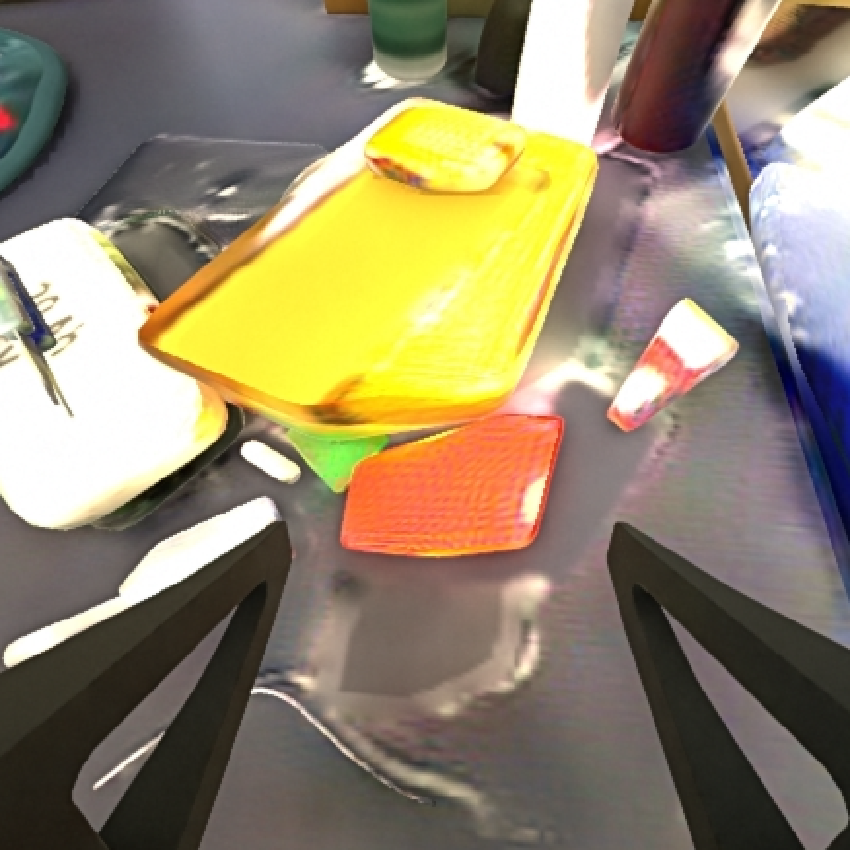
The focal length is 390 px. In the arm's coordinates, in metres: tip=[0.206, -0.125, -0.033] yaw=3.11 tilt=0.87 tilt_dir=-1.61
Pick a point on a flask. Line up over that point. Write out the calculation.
Flask: pixel (689, 14)
Spot straight below the gripper: (445, 549)
Error right in the image ~ 0.120 m
Error up in the image ~ 0.253 m
Image right, in the arm's axes = (cos(yaw), sin(yaw)) = (cos(3.11), sin(3.11)) = (-1.000, 0.032)
Image up, in the arm's axes = (-sin(yaw), cos(yaw)) = (-0.032, -1.000)
Move = error right * image right + error up * image up = 0.120 * (-1.000, 0.032) + 0.253 * (-0.032, -1.000) = (-0.128, -0.249) m
Target = tip + move = (0.206, -0.125) + (-0.128, -0.249) = (0.078, -0.374) m
Distance to move = sqrt((-0.128)**2 + (-0.249)**2) = 0.280 m
Lined up before moving (within 0.02 m)? 0.280 >= 0.02, so no
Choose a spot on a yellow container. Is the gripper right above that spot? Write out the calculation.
Yellow container: pixel (318, 335)
Spot straight below the gripper: (445, 549)
Error right in the image ~ -0.051 m
Error up in the image ~ 0.074 m
Image right, in the arm's axes = (cos(yaw), sin(yaw)) = (cos(3.11), sin(3.11)) = (-1.000, 0.032)
Image up, in the arm's axes = (-sin(yaw), cos(yaw)) = (-0.032, -1.000)
Move = error right * image right + error up * image up = -0.051 * (-1.000, 0.032) + 0.074 * (-0.032, -1.000) = (0.049, -0.076) m
Target = tip + move = (0.206, -0.125) + (0.049, -0.076) = (0.255, -0.201) m
Distance to move = sqrt(0.049**2 + (-0.076)**2) = 0.090 m
Lined up (within 0.02 m)? 0.090 >= 0.02, so no
